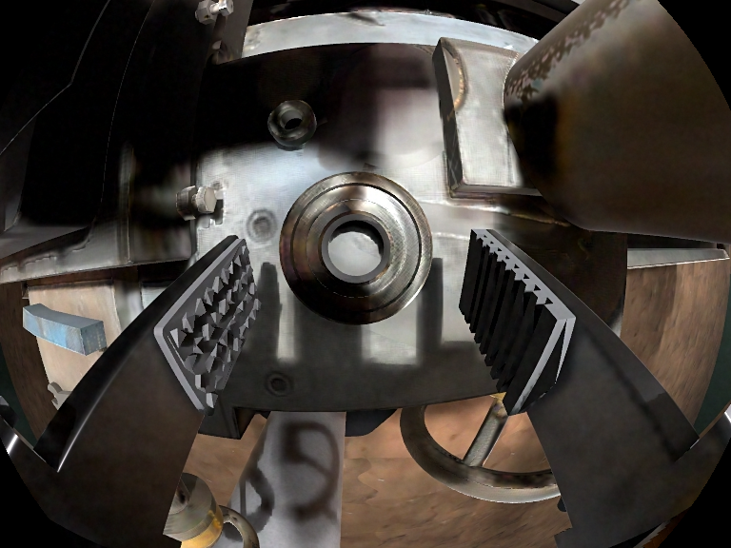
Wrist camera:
Prompt: Identify the one closer to the camera: the dark ring bearing near 371,195 or the point at 440,488.
Response: Looks like the dark ring bearing near 371,195.

Prompt: What's the distance from my viewpoint to the point at 341,81?
Response: 10.0 centimetres or so.

Prompt: how far away is the small round nut near 302,109 from the camera in this shot
Response: Approximately 9.3 centimetres.

Prompt: Can you measure the point at 426,372 to the point at 298,544?
Response: Roughly 30.3 centimetres in a straight line.

Prompt: How far does the point at 298,544 lie from the point of view of this shot?
Response: That's 20.2 centimetres.

Prompt: Estimate the real-world distance between the small round nut near 302,109 and the point at 440,488.
Response: About 137.8 centimetres, straight-line.

Prompt: For this photo, is the point at 637,303 or the point at 83,324 closer to the camera?
Response: The nearer one is the point at 83,324.

Prompt: For this image, determine the depth of the point at 426,372.
Response: Looks like 11.4 centimetres.

